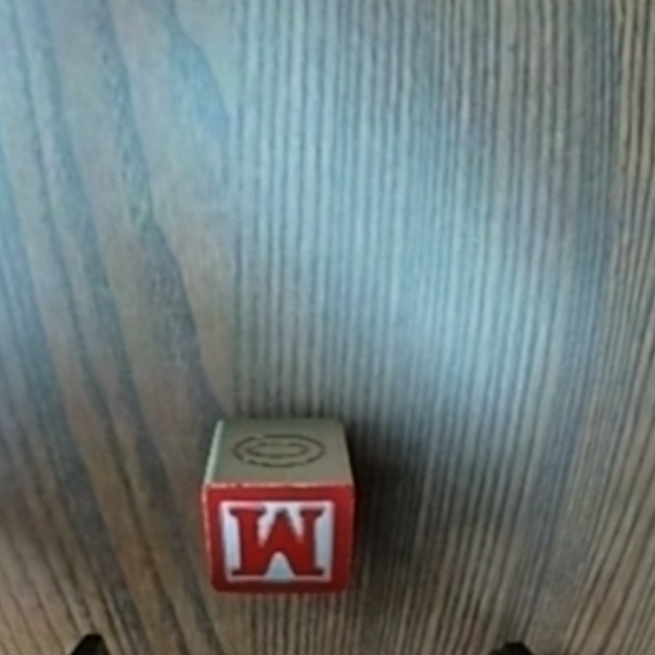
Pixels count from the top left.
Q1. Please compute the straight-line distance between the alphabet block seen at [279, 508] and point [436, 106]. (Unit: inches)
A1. 3.6

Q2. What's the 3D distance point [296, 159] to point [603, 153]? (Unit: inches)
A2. 2.9

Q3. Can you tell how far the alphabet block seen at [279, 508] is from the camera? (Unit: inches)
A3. 4.8

